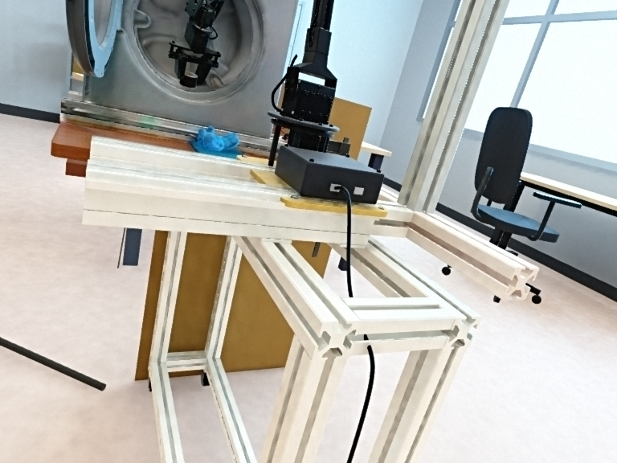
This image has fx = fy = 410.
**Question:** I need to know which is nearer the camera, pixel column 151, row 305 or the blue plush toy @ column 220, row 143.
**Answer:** the blue plush toy @ column 220, row 143

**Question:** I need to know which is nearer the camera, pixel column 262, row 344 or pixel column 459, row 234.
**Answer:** pixel column 459, row 234

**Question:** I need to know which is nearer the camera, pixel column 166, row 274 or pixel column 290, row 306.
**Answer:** pixel column 290, row 306

